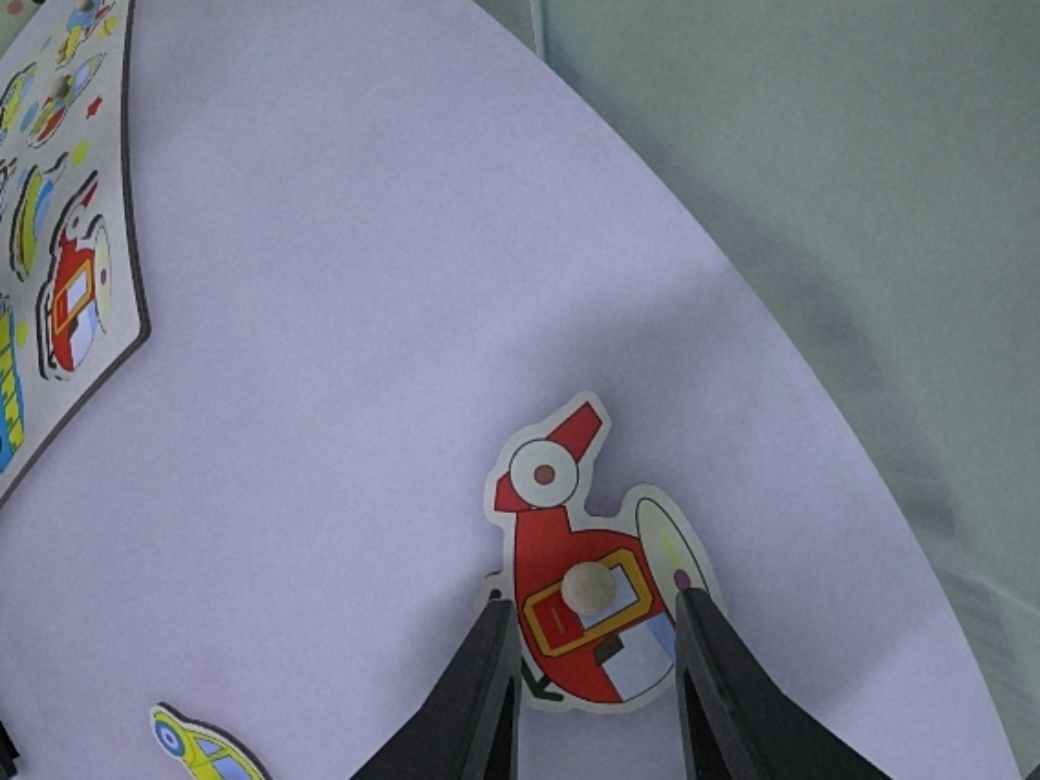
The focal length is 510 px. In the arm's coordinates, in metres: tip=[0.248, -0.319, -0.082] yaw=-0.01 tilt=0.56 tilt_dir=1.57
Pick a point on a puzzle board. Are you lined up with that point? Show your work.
Puzzle board: at (52, 262)
Going straight down, the gripper lands at: (594, 593)
Error right in the picture ~ -0.219 m
Error up in the picture ~ 0.110 m
Picture right, in the arm's axes = (cos(yaw), sin(yaw)) = (cos(-0.01), sin(-0.01)) = (1.000, -0.010)
Picture up, in the arm's axes = (-sin(yaw), cos(yaw)) = (0.010, 1.000)
Move = error right * picture right + error up * picture up = -0.219 * (1.000, -0.010) + 0.110 * (0.010, 1.000) = (-0.218, 0.112) m
New position = tip + move = (0.248, -0.319) + (-0.218, 0.112) = (0.030, -0.207) m
Length of the move = sqrt((-0.218)**2 + 0.112**2) = 0.245 m
Lined up (within 0.02 m)? 0.245 >= 0.02, so no
